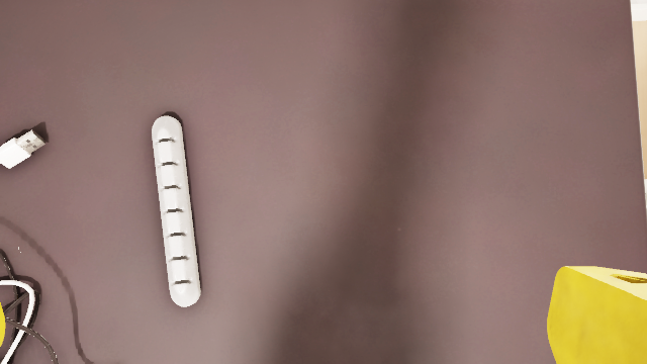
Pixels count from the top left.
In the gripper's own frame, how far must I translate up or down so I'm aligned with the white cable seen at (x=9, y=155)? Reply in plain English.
It's 3.1 inches down in the gripper's frame.
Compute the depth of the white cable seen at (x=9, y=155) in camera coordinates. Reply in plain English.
The depth is 14.6 inches.
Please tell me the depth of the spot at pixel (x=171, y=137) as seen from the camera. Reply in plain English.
I'd say 14.5 inches.
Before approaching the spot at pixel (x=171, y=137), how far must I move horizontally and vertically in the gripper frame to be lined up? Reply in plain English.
It's 3.5 inches left and 2.6 inches down in the gripper's frame.
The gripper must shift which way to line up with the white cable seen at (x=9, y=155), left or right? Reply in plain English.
That's left.
